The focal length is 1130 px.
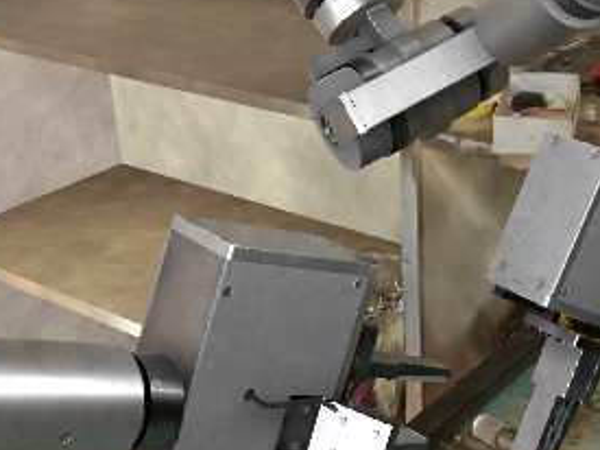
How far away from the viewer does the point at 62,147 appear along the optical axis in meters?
2.252

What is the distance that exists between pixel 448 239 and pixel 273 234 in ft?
2.907

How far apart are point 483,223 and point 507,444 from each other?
2.648 ft

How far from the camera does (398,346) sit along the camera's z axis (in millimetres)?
1510

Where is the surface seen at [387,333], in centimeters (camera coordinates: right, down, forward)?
(12.1, 15.0, 156.5)

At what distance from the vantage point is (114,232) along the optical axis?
6.762 ft

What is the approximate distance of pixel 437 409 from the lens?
35.76 inches

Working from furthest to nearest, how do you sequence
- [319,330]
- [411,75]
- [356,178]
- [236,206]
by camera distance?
[236,206] → [356,178] → [411,75] → [319,330]

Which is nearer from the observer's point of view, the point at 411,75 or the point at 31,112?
the point at 411,75

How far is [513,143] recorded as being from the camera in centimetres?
115.5

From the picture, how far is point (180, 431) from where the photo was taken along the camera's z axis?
0.451m

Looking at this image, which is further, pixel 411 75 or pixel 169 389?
pixel 411 75

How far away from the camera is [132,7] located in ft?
6.028

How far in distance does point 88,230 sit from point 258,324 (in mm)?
1658

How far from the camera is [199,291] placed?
452 millimetres

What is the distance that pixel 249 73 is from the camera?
4.849ft

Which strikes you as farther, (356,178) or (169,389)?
(356,178)

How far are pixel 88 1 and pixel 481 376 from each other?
1.177 metres

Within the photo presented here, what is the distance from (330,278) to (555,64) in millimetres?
946

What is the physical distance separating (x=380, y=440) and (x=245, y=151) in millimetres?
1663

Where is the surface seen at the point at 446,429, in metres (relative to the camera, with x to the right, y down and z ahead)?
(0.118, 0.164, 0.900)

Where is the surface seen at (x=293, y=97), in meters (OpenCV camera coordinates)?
(-0.007, -0.154, 1.378)

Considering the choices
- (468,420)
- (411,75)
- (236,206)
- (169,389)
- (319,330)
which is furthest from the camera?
(236,206)
